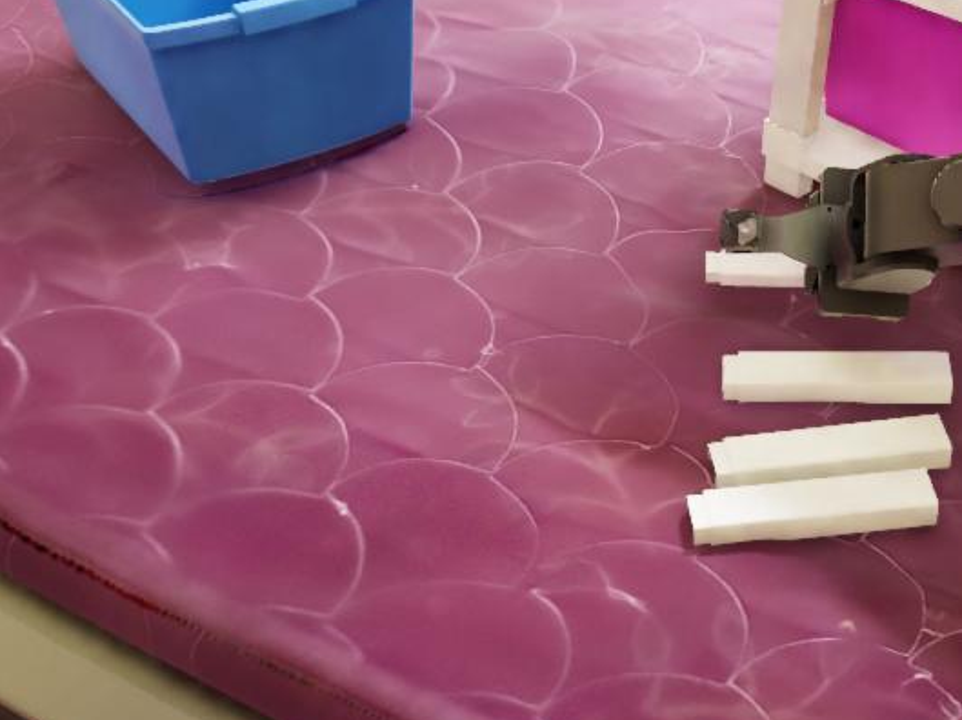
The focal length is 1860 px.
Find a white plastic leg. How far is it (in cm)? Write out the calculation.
Position in the image: (828, 384)
Opposite edges: (724, 378), (952, 378)
Size in pixels = 952 - 724 = 228 px
True size ≈ 16.1 cm
Distance from the camera = focal length × true size / size in pixels = 1860 × 16.1 / 228 = 131.3 cm
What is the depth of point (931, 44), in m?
1.380
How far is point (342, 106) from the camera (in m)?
1.517
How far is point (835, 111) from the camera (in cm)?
148.7
